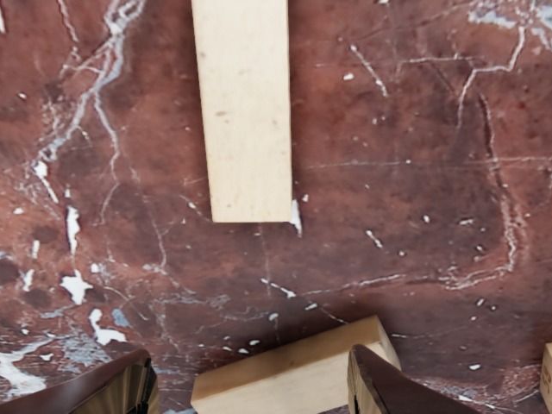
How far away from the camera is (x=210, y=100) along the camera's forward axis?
0.561ft

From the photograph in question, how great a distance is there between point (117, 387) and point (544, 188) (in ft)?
0.47

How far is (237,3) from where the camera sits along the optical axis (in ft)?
0.52

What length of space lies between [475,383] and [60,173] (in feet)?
0.56

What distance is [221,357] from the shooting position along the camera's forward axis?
0.24 m

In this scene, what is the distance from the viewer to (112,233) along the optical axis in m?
0.21

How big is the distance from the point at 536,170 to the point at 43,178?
0.16m

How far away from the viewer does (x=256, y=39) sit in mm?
162

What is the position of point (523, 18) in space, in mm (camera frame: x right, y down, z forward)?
(68, -52, 171)

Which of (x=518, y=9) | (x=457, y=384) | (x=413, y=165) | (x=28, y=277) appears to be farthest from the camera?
(x=457, y=384)

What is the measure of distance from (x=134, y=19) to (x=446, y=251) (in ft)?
0.41

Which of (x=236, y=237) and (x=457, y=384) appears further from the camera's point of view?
(x=457, y=384)

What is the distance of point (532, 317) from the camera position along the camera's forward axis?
0.738 ft

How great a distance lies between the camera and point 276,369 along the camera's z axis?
22.6 cm

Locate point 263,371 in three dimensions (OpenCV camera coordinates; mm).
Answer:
(-5, 60, 228)

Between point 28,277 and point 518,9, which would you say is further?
point 28,277

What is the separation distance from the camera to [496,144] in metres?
0.19

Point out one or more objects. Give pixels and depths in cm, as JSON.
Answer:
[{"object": "plain wood block", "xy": [240, 78], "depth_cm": 16.8}]
